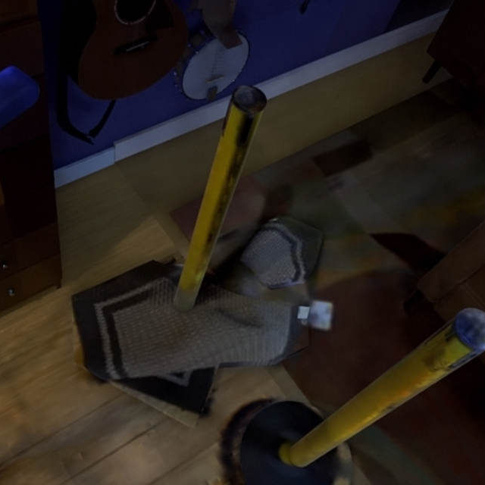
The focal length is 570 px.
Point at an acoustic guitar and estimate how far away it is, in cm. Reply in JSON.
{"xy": [147, 35], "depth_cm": 156.7}
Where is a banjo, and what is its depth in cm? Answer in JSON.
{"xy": [217, 56], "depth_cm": 194.4}
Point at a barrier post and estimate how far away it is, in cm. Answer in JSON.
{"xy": [235, 136], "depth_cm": 116.9}
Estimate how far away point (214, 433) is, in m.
1.765
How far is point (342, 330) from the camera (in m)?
1.998
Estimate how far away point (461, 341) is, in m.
0.899
